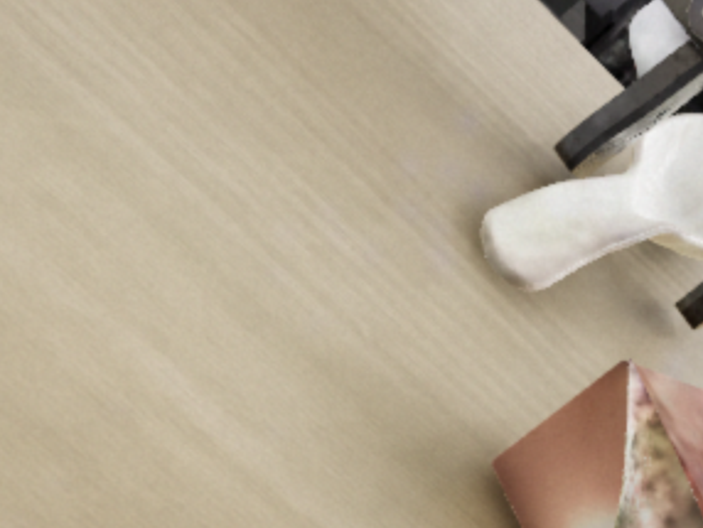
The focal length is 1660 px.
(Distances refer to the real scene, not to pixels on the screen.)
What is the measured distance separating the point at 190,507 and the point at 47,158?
0.173 ft

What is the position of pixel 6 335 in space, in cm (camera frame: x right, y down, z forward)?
(-3.8, 0.8, 18.5)

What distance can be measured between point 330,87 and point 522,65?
0.365 ft

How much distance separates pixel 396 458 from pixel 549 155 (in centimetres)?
15.4

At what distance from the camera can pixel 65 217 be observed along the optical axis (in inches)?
8.24

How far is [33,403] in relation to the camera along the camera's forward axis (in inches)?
7.13

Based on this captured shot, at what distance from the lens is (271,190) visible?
0.842ft

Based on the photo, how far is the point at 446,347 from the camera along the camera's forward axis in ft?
0.874

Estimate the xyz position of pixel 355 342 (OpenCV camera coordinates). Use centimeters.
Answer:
(0.1, 1.2, 24.5)

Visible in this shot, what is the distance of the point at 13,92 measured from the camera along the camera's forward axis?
22.0 cm

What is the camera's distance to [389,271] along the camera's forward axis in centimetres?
26.9

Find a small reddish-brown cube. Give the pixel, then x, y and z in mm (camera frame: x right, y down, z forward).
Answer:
(596,475), at (35, 30, 237)

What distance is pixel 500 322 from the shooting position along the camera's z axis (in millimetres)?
289

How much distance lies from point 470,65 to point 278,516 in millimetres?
189

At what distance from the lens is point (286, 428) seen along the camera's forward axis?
8.48 inches
